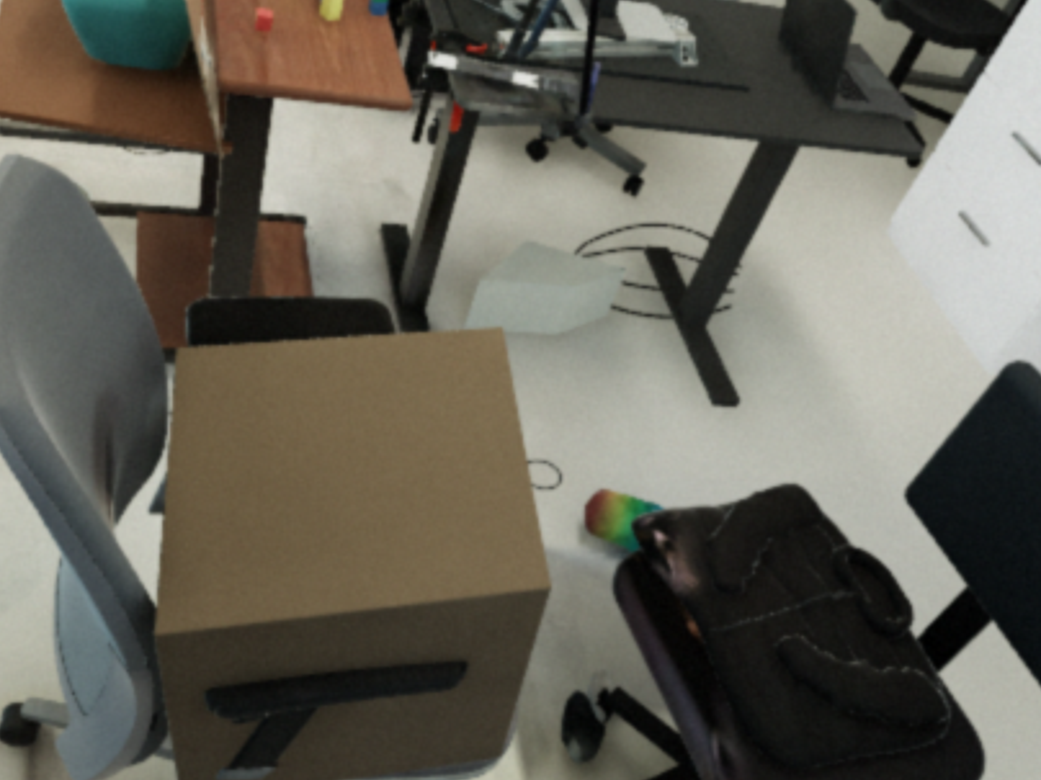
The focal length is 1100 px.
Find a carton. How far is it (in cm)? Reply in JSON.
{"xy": [387, 539], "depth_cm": 105.9}
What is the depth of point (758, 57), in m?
2.403
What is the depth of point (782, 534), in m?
1.704
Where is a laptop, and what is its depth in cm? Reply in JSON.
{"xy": [825, 55], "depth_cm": 228.1}
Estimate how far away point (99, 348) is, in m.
1.211
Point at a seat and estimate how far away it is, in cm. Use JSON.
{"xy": [985, 500], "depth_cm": 157.7}
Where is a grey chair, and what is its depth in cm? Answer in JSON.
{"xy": [45, 302], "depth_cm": 107.9}
